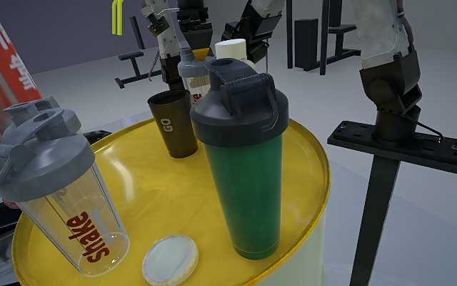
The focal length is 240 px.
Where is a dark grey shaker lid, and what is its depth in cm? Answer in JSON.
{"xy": [228, 122], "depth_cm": 19.5}
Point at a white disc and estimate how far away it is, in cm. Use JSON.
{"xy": [168, 255], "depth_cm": 32.0}
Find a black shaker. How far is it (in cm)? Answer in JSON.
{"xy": [167, 102], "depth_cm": 54.6}
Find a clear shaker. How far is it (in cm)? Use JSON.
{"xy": [49, 171], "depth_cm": 23.0}
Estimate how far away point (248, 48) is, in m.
0.599
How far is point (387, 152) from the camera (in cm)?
43.4
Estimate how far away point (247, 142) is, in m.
0.201
